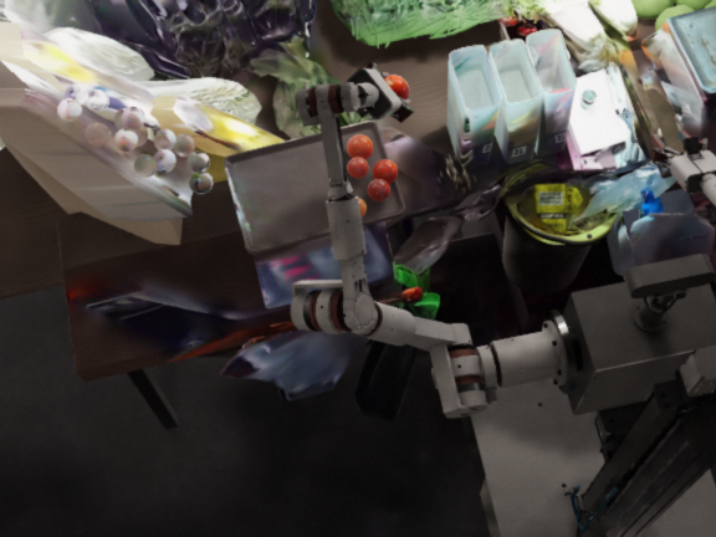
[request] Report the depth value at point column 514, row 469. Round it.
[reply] About 268 centimetres.
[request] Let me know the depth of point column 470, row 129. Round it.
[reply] About 226 centimetres.
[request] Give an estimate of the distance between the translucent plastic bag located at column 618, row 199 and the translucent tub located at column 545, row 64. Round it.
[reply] About 34 centimetres.
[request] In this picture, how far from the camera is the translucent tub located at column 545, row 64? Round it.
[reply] About 234 centimetres.
